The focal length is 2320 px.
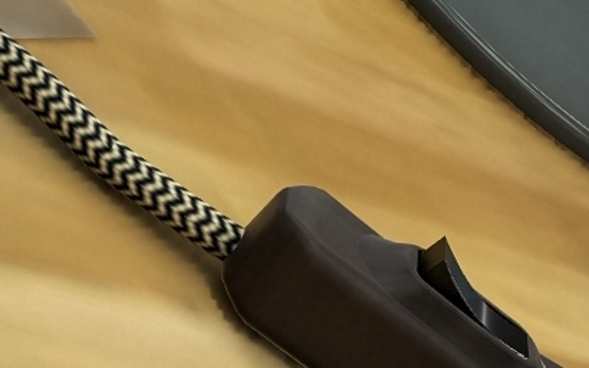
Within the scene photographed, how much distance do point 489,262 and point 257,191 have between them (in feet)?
0.195

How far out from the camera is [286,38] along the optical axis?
0.422 meters

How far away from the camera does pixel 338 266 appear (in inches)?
12.66

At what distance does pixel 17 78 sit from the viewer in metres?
0.328

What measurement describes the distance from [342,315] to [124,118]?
0.052 meters

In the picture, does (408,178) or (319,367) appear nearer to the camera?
(319,367)

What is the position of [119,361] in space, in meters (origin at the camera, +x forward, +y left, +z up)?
(0.300, 0.023, -0.023)

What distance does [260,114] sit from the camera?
0.389m

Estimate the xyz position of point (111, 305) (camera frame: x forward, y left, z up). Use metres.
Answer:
(0.309, 0.024, -0.016)

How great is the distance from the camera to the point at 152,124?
35.8cm

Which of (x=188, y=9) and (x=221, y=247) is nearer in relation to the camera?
(x=221, y=247)

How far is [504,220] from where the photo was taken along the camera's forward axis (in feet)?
1.404

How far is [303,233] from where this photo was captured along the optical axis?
32.2 cm

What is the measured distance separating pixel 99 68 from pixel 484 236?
8.9cm

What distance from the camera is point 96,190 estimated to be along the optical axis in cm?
33.0

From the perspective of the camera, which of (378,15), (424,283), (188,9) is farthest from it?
(378,15)
